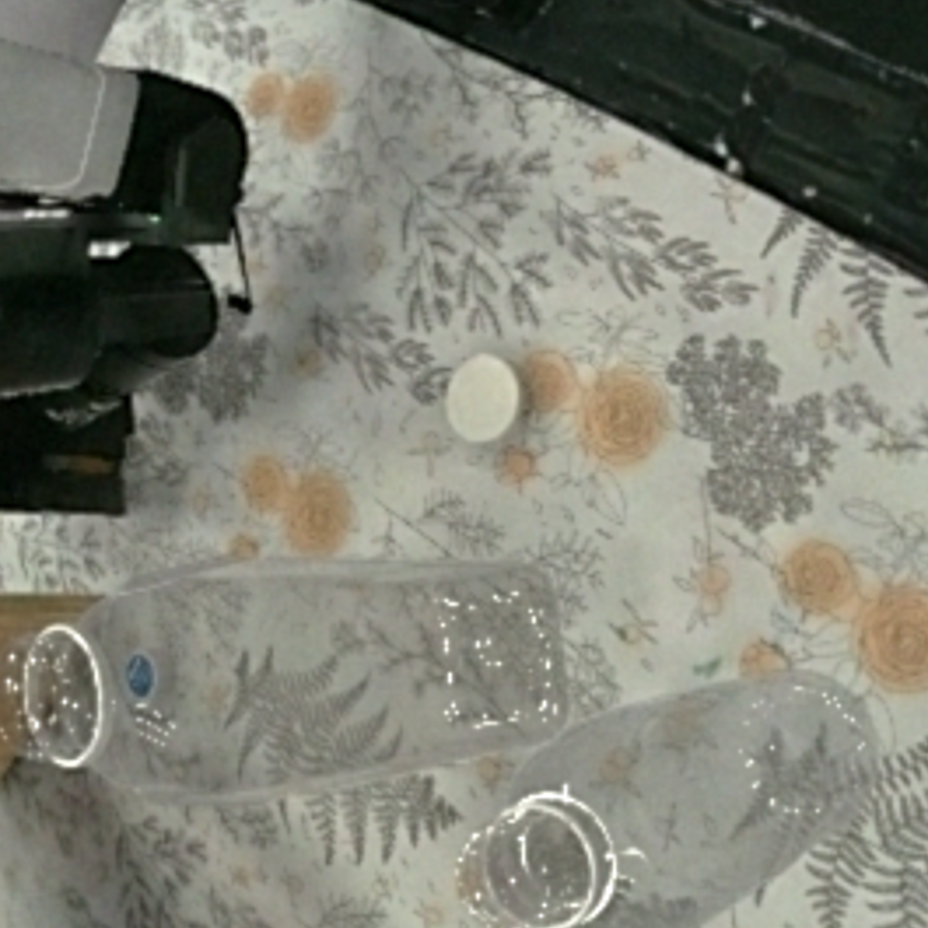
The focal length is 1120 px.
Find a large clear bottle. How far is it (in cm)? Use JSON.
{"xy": [253, 681], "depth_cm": 31.1}
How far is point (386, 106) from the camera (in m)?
0.541
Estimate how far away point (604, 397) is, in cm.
46.3
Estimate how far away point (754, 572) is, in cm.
42.2
